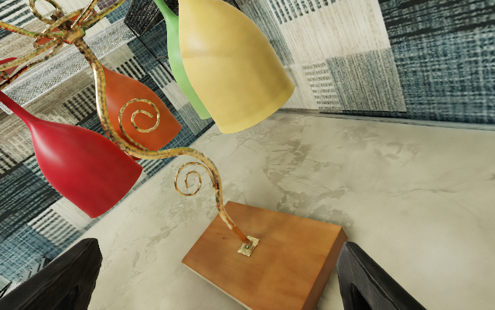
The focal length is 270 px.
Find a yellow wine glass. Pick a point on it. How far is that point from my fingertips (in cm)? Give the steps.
Where the fingertips would meet: pixel (222, 254), depth: about 10.0 cm
Yellow wine glass: pixel (242, 82), depth: about 21.1 cm
Ahead = object depth - fingertip depth = 21.1 - 10.0 = 11.1 cm
Right of the fingertips: about 0.5 cm
Down from the fingertips: about -9.3 cm
Total distance = sqrt(ahead^2 + right^2 + down^2) = sqrt(11.1^2 + 0.5^2 + (-9.3)^2) = 14.5 cm
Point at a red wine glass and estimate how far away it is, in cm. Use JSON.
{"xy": [62, 158], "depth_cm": 27.5}
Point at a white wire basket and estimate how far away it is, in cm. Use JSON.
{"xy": [43, 63], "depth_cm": 63.2}
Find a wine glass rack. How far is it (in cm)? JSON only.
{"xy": [299, 263], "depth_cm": 29.0}
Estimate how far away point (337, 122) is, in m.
0.498
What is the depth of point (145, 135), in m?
0.335
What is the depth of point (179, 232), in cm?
50.5
